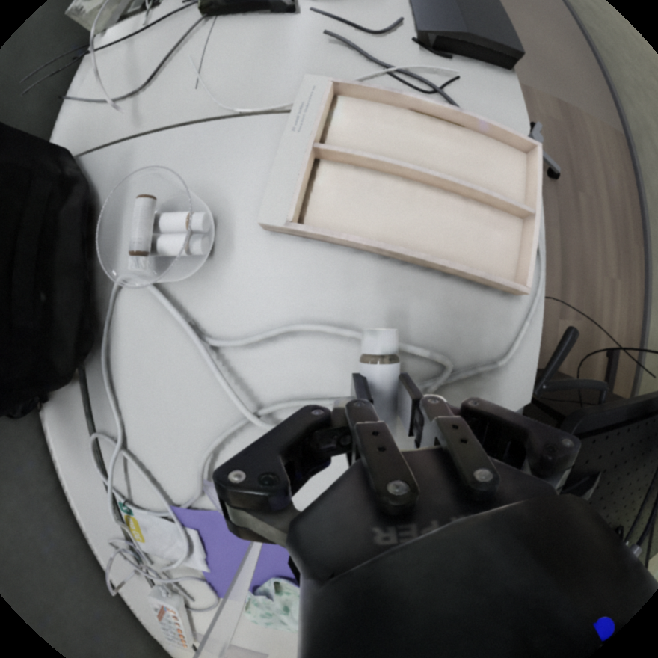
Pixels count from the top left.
- Guess how far the wooden tray @ (449, 216) is from the lens. Answer in mm.
- about 267mm
- How far does the camera sit from point (288, 651) (mm)?
- about 390mm
- distance from the dark grey box @ (464, 22) to the wooden tray @ (449, 216) (mm)?
- about 273mm
- How far is the cable @ (509, 355) from me, looking through this camera (mm)?
- about 281mm
- distance camera the dark grey box @ (464, 22)
Answer in mm.
- about 187mm
